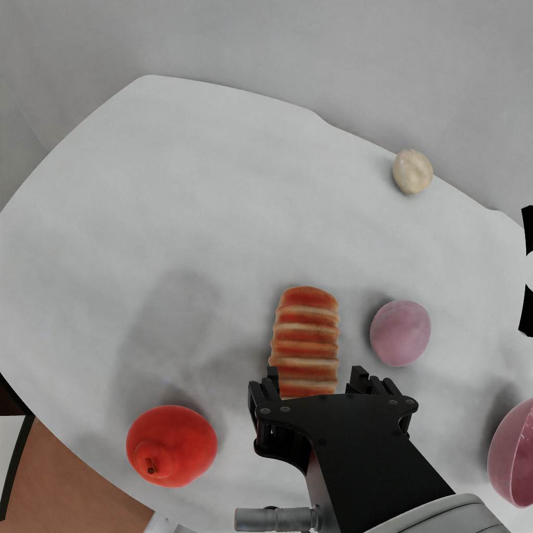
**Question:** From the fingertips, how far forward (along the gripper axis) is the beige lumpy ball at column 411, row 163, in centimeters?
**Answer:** 11.7 cm

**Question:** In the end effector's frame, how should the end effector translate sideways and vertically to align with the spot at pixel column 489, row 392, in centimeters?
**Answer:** right 25.3 cm, down 7.9 cm

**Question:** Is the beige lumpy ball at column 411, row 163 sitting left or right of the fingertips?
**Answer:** right

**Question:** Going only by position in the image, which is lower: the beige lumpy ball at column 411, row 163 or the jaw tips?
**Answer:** the jaw tips

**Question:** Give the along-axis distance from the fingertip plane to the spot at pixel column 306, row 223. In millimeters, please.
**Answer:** 129 mm

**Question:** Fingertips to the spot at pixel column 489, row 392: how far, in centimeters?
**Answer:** 26.9 cm

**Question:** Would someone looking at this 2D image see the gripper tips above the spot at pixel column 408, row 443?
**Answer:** yes

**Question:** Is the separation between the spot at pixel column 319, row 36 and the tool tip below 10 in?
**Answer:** no

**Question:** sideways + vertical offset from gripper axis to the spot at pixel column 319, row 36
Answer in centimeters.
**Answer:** right 4.5 cm, up 41.9 cm

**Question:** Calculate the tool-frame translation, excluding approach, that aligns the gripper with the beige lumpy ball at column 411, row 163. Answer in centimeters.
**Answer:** right 16.2 cm, up 22.1 cm

